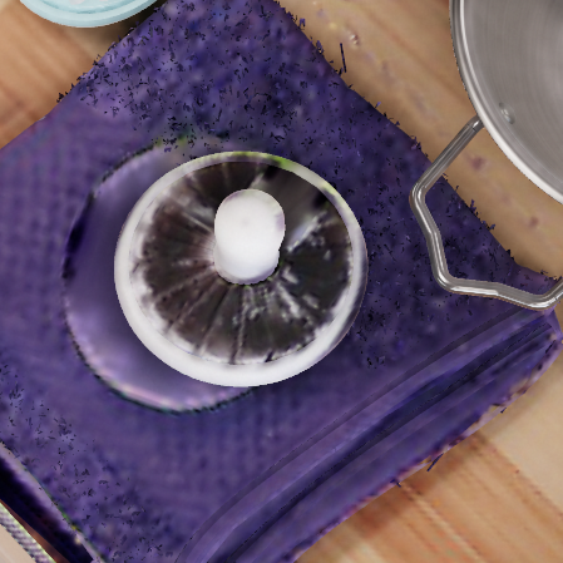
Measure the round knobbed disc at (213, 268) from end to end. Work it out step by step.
Physical span ≈ 4.8 cm
Opposite edges: (114, 268), (368, 268)
Span in the image = 368 - 114 = 254 px
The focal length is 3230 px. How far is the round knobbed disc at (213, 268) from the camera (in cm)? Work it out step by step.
Depth = focal length × physical span / span in the image = 3230 × 4.8 / 254 = 61.0 cm
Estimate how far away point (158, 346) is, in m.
0.600
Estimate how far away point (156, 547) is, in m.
0.598
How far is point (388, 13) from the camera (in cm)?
65.7
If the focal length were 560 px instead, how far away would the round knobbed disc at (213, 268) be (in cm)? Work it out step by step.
Depth = focal length × physical span / span in the image = 560 × 4.8 / 254 = 10.6 cm
